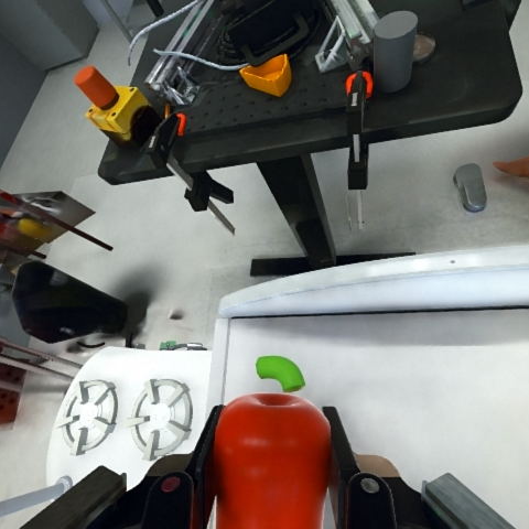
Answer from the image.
Input: Could you work out the full three-part move from my fingertips to the grey cylinder at [399, 41]?
(1) right: 13.0 centimetres / up: 30.0 centimetres / forward: 18.9 centimetres (2) left: 13.0 centimetres / down: 30.0 centimetres / forward: 18.9 centimetres (3) right: 13.0 centimetres / down: 30.0 centimetres / forward: 18.9 centimetres (4) left: 13.0 centimetres / up: 30.0 centimetres / forward: 18.9 centimetres
Output: 1
Input: Does the orange yellow wedge dish at [274, 84] lie closer than 20 centimetres to the tips of the claw?
(1) No (2) Yes
Output: 1
Input: State the up/down offset of the black orange clamp at [356, 87] from the gripper's pointing line in the gripper's own frame.
(1) down: 25.5 centimetres (2) up: 25.5 centimetres
Output: 2
Input: Would the black orange clamp at [356, 87] remain out ahead of the end effector after it moves 40 centimetres forward?
(1) No (2) Yes
Output: 1
